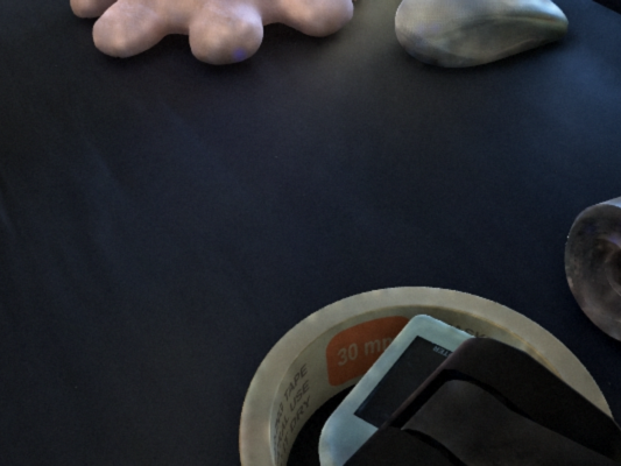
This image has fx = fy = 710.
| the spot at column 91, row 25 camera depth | 44.7 centimetres |
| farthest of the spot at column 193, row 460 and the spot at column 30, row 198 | the spot at column 30, row 198 |
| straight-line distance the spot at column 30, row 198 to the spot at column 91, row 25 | 17.7 centimetres |
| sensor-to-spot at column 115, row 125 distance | 35.5 centimetres |
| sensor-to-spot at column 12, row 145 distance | 34.7 centimetres |
